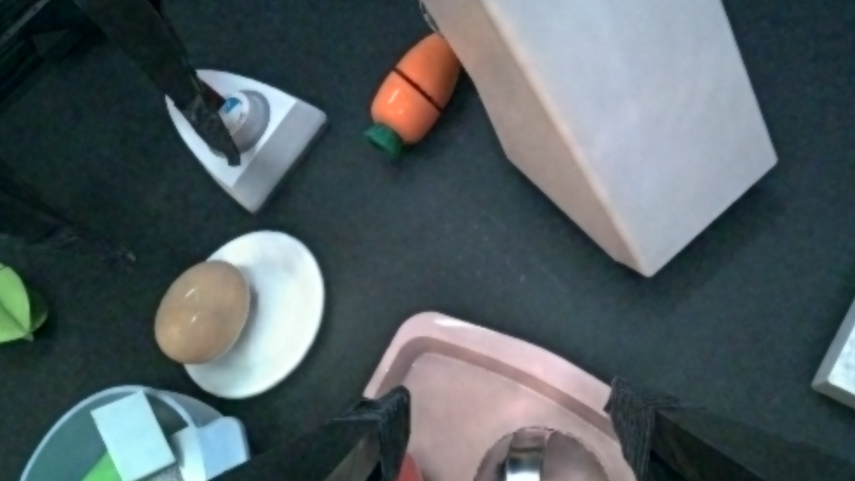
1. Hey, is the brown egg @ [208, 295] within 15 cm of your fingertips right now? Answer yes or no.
no
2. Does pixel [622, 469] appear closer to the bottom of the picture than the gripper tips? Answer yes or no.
Yes.
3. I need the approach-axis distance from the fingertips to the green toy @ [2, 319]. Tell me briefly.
Something like 17.2 cm.
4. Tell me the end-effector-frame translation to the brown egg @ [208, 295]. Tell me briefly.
Move 15.0 cm left, 2.7 cm down and 12.6 cm forward.
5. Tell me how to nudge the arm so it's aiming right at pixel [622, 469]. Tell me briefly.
I'd say 5.5 cm right and 7.6 cm down.
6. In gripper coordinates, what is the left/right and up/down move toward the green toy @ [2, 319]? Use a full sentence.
It's 30.9 cm left and 6.4 cm down in the gripper's frame.
